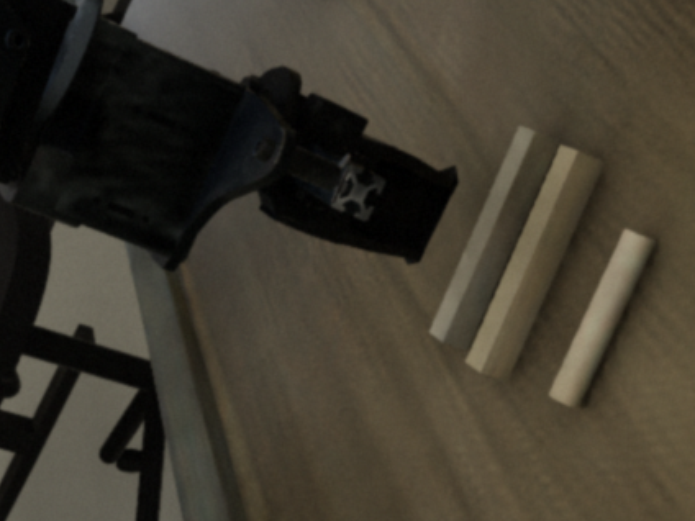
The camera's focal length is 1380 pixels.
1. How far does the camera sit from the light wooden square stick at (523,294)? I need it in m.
Close to 0.395 metres.
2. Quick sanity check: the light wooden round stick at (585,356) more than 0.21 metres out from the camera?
yes
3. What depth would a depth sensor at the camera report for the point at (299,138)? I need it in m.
Somewhere near 0.333 metres.
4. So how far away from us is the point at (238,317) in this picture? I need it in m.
0.591 metres, roughly.
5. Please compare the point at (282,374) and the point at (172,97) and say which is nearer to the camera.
The point at (172,97), I think.
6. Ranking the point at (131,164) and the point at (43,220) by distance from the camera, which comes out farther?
That would be the point at (43,220).
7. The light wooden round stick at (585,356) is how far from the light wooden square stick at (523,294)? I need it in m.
Close to 0.037 metres.
